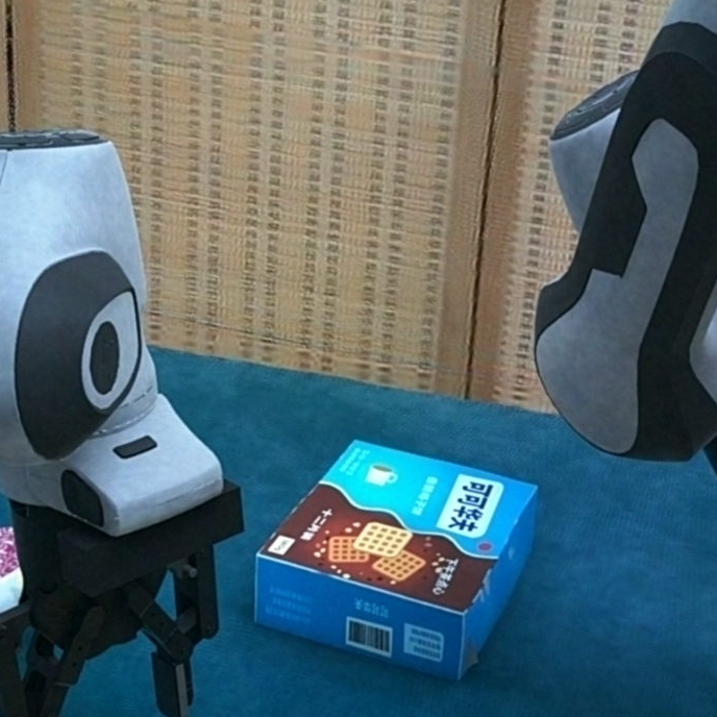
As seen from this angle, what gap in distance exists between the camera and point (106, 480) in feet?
2.670

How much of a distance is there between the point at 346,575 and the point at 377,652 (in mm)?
55

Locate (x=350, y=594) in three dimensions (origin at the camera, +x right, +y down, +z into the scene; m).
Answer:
(-0.005, 0.148, 1.093)

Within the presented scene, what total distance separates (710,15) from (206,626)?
48.7cm

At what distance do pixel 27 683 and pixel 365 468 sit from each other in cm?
36.1

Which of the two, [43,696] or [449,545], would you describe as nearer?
[43,696]

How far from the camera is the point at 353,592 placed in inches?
42.97

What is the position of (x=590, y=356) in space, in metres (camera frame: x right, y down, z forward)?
(0.099, -0.001, 0.745)

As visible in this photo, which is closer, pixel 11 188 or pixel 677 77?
pixel 677 77

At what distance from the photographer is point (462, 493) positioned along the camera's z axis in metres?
1.188

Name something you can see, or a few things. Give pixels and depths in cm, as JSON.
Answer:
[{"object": "cookie box", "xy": [453, 567], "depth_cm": 110.9}]

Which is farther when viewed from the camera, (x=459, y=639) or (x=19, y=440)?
(x=459, y=639)

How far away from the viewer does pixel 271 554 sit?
1.110 m

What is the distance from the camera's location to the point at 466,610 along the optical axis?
3.512 ft

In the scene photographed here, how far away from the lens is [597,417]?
76.2cm

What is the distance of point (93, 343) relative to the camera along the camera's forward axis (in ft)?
2.461

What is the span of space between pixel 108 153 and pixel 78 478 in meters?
0.153

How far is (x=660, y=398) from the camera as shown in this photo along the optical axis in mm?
736
